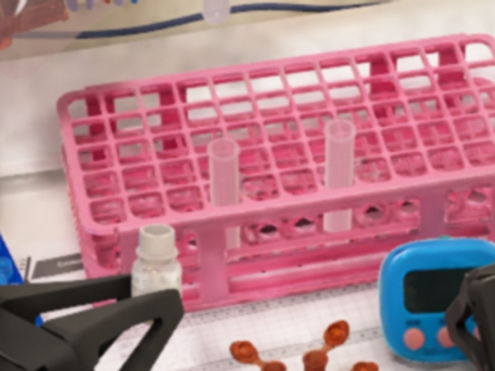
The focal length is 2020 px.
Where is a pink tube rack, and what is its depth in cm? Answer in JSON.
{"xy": [278, 158], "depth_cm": 114.3}
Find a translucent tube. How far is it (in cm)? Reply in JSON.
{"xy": [334, 131], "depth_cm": 103.3}
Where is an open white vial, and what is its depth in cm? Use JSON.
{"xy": [152, 261], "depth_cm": 89.4}
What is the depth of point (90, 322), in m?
0.851
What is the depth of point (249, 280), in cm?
108.2
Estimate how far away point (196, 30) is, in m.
1.218
